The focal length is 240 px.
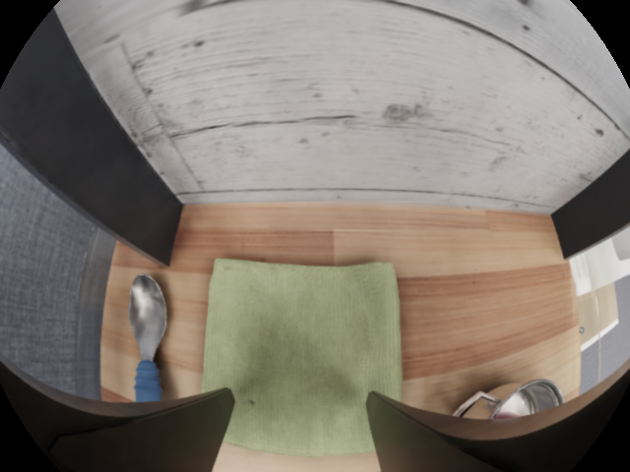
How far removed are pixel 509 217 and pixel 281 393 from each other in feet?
0.677

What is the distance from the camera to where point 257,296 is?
12.0 cm

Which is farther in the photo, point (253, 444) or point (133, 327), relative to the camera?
point (133, 327)

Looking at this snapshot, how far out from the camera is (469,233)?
0.145m

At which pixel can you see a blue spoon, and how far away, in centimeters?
(153, 311), 12.1 centimeters

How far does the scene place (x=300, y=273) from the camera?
126 mm

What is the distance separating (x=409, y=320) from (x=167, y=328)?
144 millimetres

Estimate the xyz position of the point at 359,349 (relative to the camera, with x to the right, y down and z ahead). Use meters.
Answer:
(0.023, 0.057, 0.110)

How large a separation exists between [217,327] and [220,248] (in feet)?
0.162

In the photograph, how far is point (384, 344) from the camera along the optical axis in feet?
0.358

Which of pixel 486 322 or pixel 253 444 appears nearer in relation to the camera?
pixel 253 444

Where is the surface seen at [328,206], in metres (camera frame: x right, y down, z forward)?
(0.008, -0.019, 0.152)

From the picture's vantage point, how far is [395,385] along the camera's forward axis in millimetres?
101

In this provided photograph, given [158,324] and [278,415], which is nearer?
[278,415]

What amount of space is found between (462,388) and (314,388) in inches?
3.59

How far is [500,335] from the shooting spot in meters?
0.116

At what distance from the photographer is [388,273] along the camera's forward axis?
0.122 metres

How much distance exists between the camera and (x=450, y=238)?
0.144m
